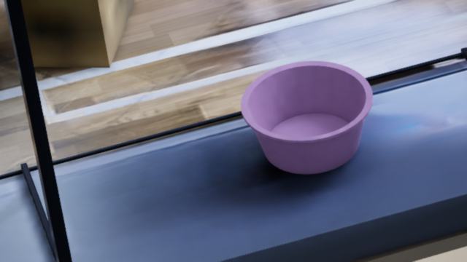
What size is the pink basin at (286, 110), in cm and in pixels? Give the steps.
Real size ≈ 28.6 cm
Edge pixels: (243, 117), (365, 117)
Size in pixels = 365 - 243 = 122 px
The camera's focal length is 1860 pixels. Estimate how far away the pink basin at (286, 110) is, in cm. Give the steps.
Distance = focal length · real size / size in pixels = 1860 · 28.6 / 122 = 436.0 cm
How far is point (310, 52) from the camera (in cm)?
495.0
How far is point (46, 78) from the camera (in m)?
4.987
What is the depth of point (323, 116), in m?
4.527
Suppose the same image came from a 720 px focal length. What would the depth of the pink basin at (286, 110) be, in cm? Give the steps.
Distance = focal length · real size / size in pixels = 720 · 28.6 / 122 = 168.8 cm
